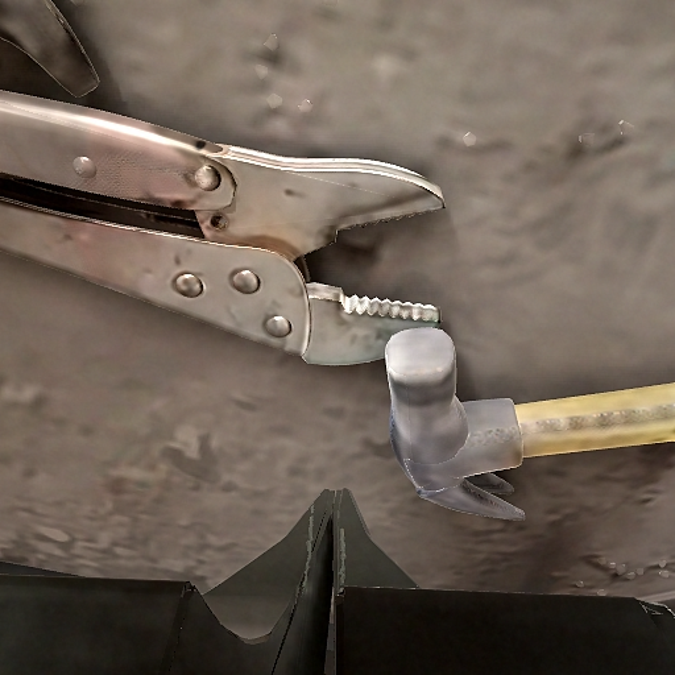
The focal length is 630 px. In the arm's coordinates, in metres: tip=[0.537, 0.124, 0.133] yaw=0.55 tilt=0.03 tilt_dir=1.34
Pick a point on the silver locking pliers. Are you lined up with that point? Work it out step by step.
Silver locking pliers: at (241, 295)
Where the gripper would land: (341, 308)
Offset right in the image ~ -0.030 m
Offset up in the image ~ 0.007 m
Image right, in the arm's axes = (cos(yaw), sin(yaw)) = (cos(0.55), sin(0.55)) = (0.853, 0.523)
Image up, in the arm's axes = (-sin(yaw), cos(yaw)) = (-0.523, 0.853)
Move = offset right * image right + offset up * image up = -0.030 * (0.853, 0.523) + 0.007 * (-0.523, 0.853) = (-0.029, -0.010) m
New position = tip + move = (0.537, 0.124) + (-0.029, -0.010) = (0.508, 0.114) m
Distance to move = sqrt((-0.029)**2 + (-0.010)**2) = 0.031 m
Lined up (within 0.02 m)? 0.031 >= 0.02, so no
